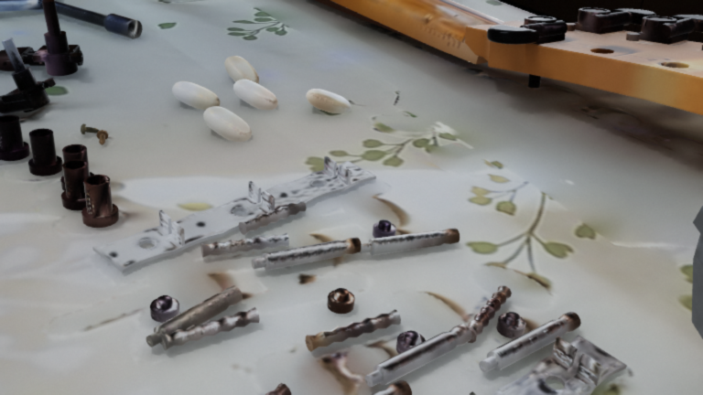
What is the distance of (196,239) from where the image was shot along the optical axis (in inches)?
9.00

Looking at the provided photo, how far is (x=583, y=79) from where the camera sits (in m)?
0.327

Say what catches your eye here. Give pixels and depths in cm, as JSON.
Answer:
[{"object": "wooden guitar", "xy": [591, 63], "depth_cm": 32.2}, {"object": "silver tuner plate", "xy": [167, 234], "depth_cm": 23.0}, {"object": "black tuning peg", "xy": [28, 101], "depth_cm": 29.7}, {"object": "tuner post", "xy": [408, 360], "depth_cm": 18.2}, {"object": "tuner worm", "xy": [198, 331], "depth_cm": 18.7}]

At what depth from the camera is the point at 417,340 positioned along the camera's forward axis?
0.190 metres

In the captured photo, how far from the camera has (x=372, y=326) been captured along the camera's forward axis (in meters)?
0.195

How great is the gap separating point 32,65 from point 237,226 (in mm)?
174

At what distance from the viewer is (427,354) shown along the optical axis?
185mm

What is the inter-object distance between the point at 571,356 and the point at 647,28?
21.6 centimetres

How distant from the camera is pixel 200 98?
0.319m

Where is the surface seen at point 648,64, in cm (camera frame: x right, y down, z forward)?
(12.2, -5.5, 30.3)

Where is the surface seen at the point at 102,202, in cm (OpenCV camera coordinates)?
(-7.8, 0.2, 23.1)

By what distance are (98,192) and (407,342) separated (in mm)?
108

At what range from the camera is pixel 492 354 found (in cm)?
18.7

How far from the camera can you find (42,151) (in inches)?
10.09

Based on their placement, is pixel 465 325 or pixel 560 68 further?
pixel 560 68

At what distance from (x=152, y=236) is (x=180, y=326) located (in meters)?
0.049

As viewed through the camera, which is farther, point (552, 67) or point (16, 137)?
point (552, 67)

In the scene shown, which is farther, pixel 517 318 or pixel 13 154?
pixel 13 154
